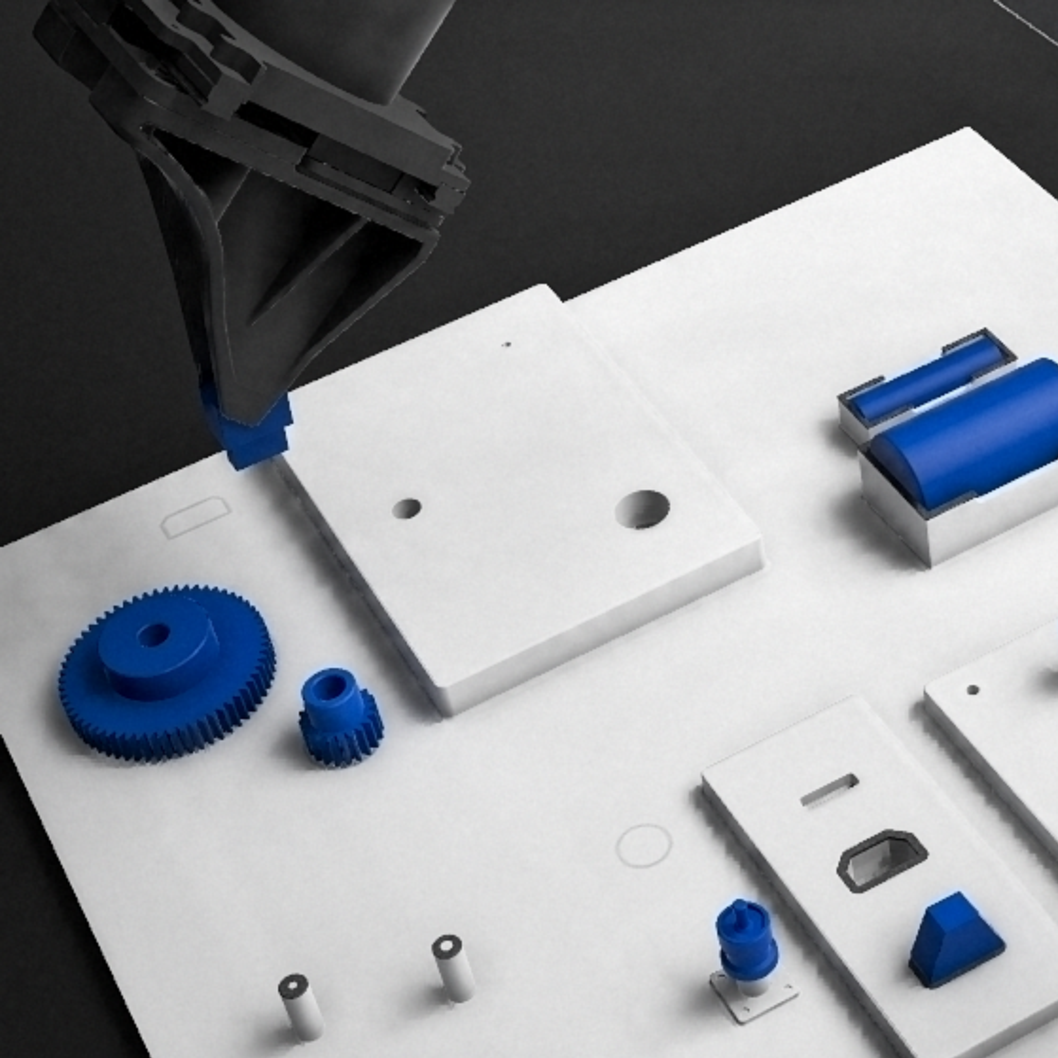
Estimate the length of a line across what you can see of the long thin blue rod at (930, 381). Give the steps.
Physical size ≈ 5.0 cm
Edge pixels: (859, 414), (999, 350)
Size in the image = √((999 − 859)² + (414 − 350)²) = 154 px
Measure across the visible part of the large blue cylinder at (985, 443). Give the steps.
Physical size ≈ 3.0 cm
Edge pixels: (962, 393), (1005, 484)
Size in the image = √((1005 − 962)² + (484 − 393)²) = 101 px
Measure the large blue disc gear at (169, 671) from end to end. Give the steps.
Physical size ≈ 6.2 cm
Edge pixels: (64, 710), (269, 635)
Size in the image = √((269 − 64)² + (710 − 635)²) = 218 px
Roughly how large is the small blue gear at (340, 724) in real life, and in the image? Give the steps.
Physical size ≈ 2.6 cm
Edge pixels: (323, 670), (352, 758)
Size in the image = √((352 − 323)² + (758 − 670)²) = 93 px
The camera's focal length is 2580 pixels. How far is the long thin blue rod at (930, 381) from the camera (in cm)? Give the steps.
Distance = focal length × physical size / size in the image = 2580 × 5.0 / 154 = 83.8 cm
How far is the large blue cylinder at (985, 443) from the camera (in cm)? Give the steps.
Distance = focal length × physical size / size in the image = 2580 × 3.0 / 101 = 76.6 cm
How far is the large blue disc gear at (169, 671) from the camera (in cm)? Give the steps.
Distance = focal length × physical size / size in the image = 2580 × 6.2 / 218 = 73.4 cm
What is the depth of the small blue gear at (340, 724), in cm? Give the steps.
Distance = focal length × physical size / size in the image = 2580 × 2.6 / 93 = 72.1 cm
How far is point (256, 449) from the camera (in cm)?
72.8
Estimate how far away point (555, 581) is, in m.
0.747
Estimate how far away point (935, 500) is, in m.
0.740
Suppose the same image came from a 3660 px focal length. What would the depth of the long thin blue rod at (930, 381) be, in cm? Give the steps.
Distance = focal length × physical size / size in the image = 3660 × 5.0 / 154 = 118.8 cm
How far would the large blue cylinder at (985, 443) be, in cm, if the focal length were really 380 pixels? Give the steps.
Distance = focal length × physical size / size in the image = 380 × 3.0 / 101 = 11.3 cm
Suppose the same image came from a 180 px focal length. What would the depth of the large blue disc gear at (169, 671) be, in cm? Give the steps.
Distance = focal length × physical size / size in the image = 180 × 6.2 / 218 = 5.1 cm
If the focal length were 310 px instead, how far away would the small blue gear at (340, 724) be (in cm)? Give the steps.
Distance = focal length × physical size / size in the image = 310 × 2.6 / 93 = 8.7 cm
